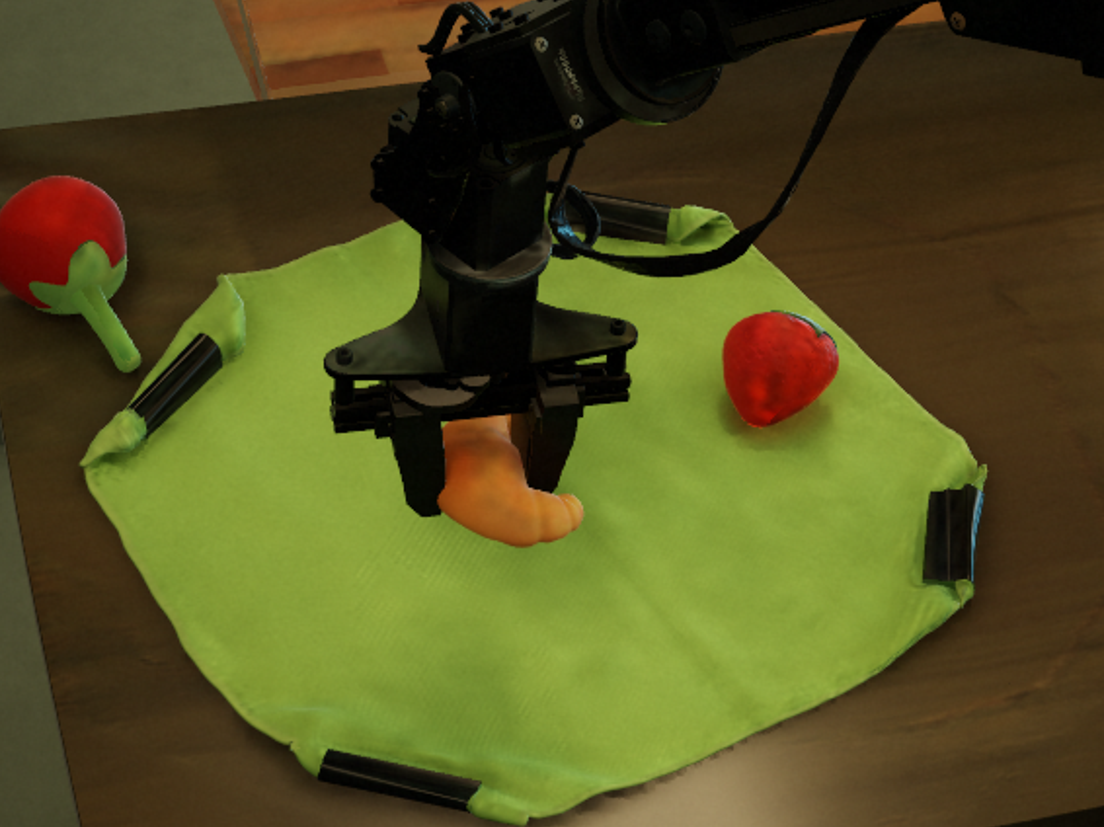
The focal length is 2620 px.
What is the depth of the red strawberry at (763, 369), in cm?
100.8
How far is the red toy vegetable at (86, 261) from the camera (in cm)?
100.4
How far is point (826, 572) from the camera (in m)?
0.952
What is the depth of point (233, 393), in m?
0.998
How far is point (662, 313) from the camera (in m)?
1.049
